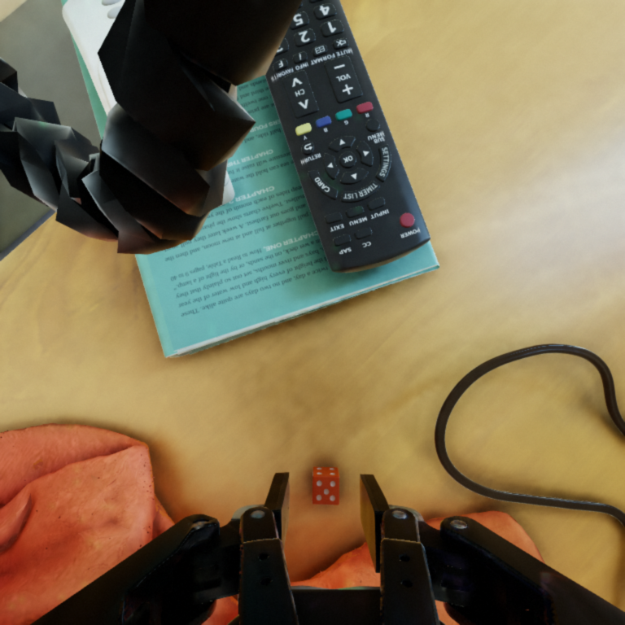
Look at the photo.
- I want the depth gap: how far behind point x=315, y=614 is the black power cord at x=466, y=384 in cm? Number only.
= 8.8
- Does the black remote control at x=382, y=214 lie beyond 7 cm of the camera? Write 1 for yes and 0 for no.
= 1
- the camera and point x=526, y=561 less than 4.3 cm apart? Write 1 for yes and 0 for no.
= 0
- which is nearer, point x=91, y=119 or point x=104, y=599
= point x=104, y=599
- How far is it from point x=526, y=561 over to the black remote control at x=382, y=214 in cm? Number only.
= 13.6
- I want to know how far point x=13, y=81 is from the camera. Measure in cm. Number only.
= 3.3
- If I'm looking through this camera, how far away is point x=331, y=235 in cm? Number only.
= 15.6
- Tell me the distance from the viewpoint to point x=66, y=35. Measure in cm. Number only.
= 32.6
